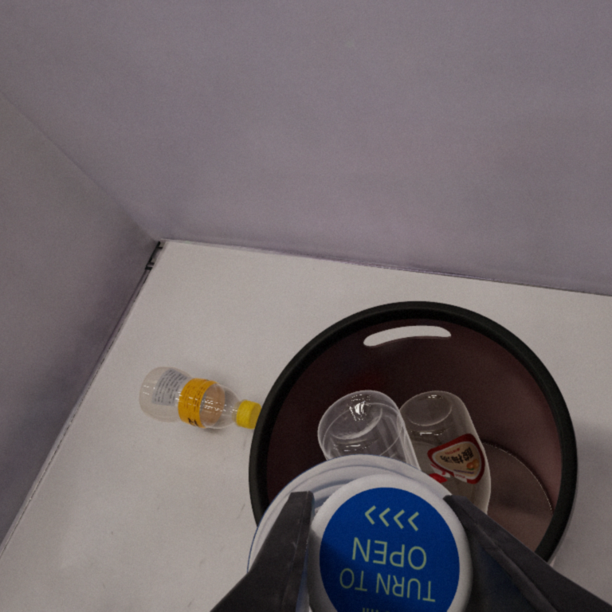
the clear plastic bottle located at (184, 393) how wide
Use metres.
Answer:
It's about 0.055 m across.
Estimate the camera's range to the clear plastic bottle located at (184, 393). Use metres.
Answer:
Looks like 0.668 m.
